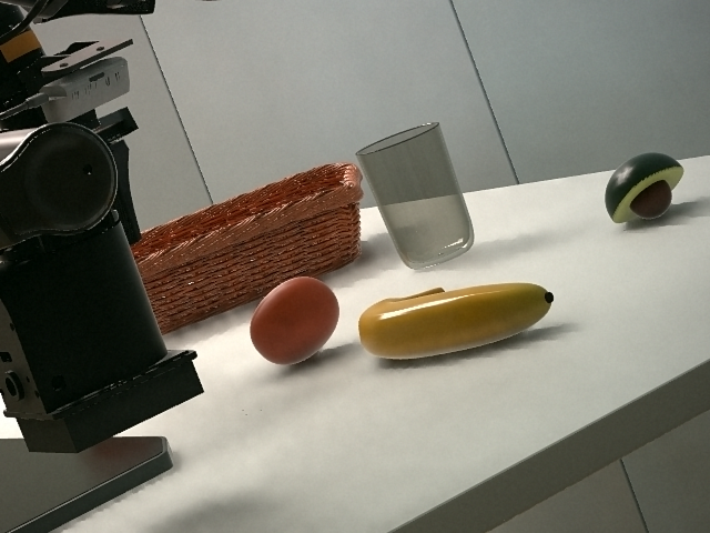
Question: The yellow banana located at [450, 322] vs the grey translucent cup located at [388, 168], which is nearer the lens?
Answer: The yellow banana is in front.

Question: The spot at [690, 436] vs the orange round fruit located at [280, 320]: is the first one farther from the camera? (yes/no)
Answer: Yes.

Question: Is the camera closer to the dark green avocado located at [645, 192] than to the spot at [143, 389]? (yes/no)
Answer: No.

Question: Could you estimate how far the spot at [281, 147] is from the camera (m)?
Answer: Approximately 2.69 meters.

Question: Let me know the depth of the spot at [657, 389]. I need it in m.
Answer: It's about 1.42 meters away.

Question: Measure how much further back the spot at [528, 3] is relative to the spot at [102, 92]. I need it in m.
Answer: It's 0.49 meters farther away.

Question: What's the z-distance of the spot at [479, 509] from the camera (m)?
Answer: It's roughly 1.36 meters from the lens.

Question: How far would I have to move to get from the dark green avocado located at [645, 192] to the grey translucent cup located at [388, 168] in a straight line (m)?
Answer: My estimate is 0.23 meters.

